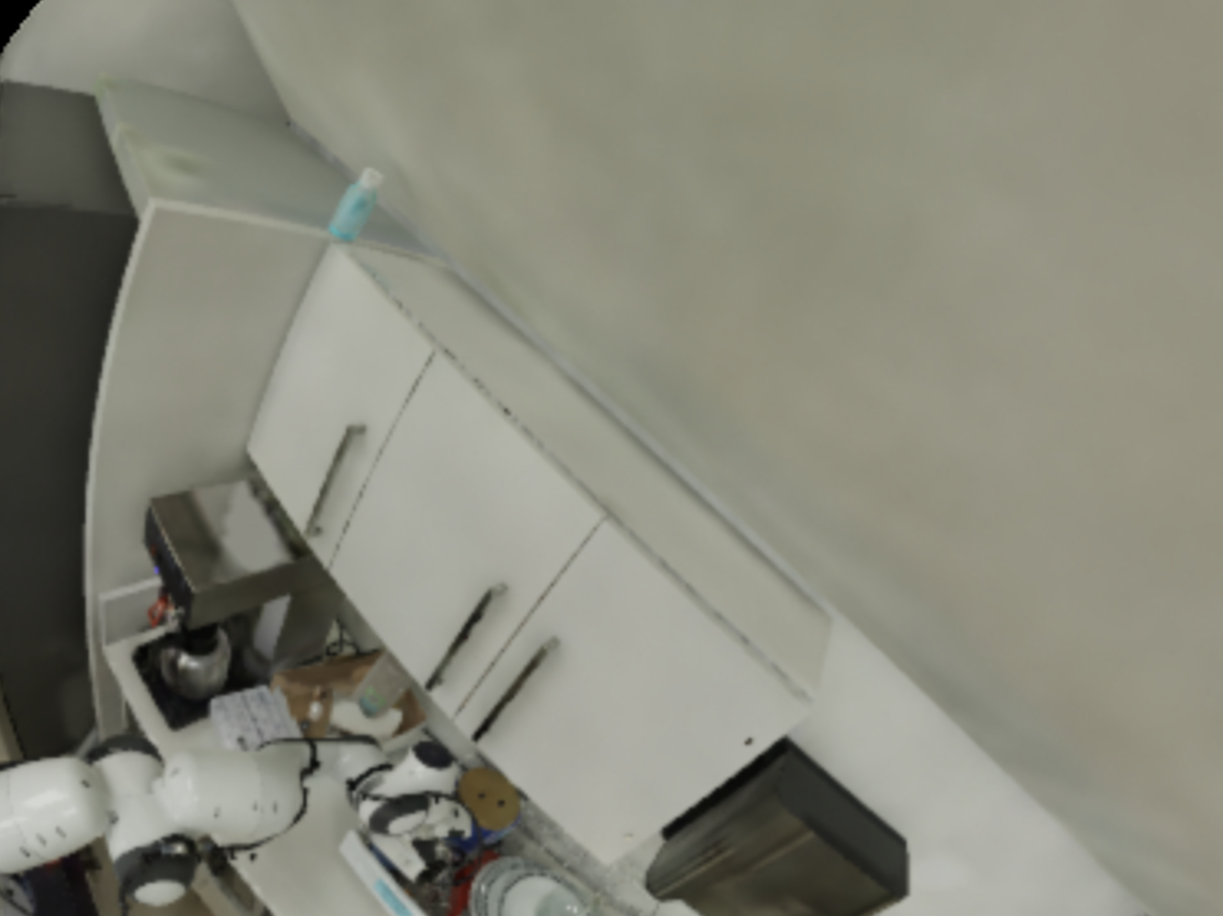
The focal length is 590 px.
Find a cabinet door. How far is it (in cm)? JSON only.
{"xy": [657, 680], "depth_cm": 72.2}
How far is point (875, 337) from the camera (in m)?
0.408
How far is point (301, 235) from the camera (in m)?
0.690
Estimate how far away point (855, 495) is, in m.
0.625
